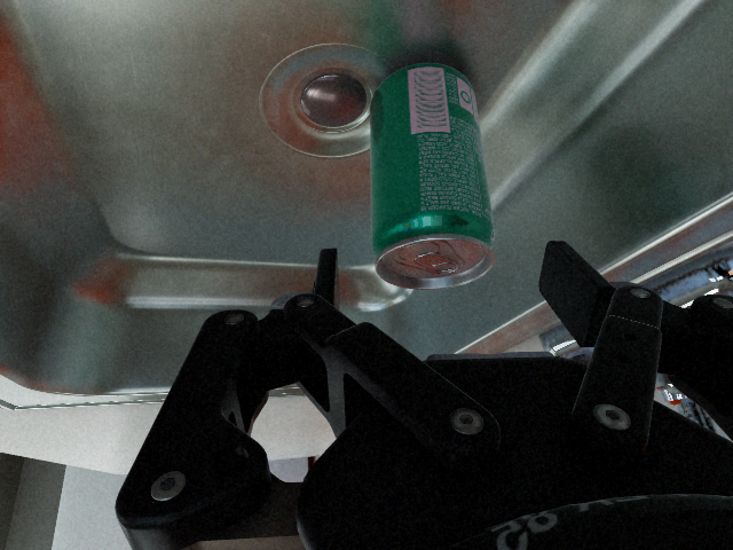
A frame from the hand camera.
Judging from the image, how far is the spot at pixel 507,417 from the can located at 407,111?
15.7 centimetres.
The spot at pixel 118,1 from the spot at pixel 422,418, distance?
20.1 centimetres.
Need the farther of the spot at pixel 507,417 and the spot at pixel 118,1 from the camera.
The spot at pixel 118,1.
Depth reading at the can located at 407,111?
19.9 centimetres.
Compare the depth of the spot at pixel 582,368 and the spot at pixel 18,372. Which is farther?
The spot at pixel 18,372.
